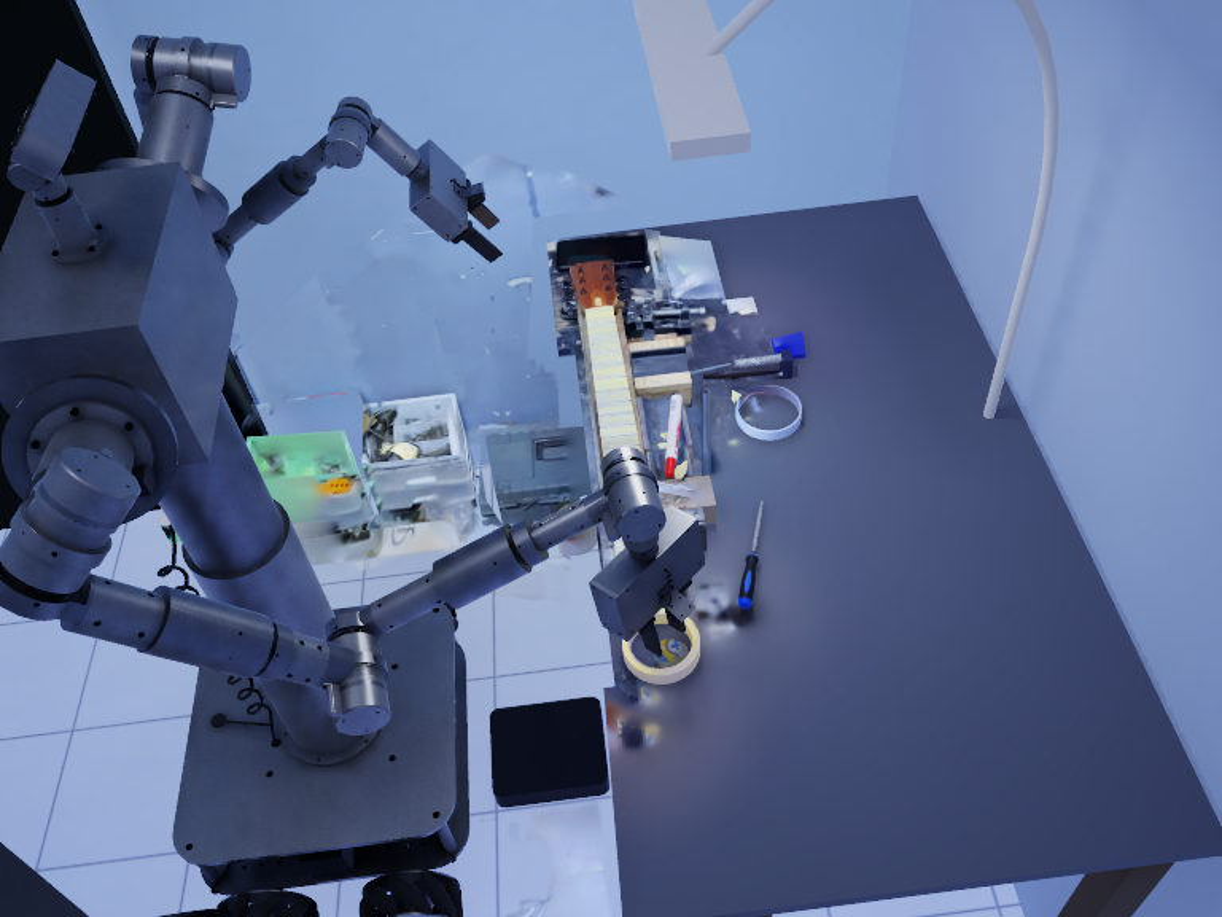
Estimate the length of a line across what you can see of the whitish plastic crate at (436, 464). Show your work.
Physical span: about 23.6 cm
Opposite edges: (366, 476), (470, 460)
Span in the image = sqrt((470 - 366)^2 + (476 - 460)^2) = 105 px
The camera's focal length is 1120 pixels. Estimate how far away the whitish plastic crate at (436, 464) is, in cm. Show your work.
Depth = focal length * physical span / span in the image = 1120 * 23.6 / 105 = 251.7 cm
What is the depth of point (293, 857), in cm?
202.2
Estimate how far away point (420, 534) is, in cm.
261.2
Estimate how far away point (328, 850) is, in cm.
194.5
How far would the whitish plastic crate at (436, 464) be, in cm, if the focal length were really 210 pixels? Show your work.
Depth = focal length * physical span / span in the image = 210 * 23.6 / 105 = 47.2 cm
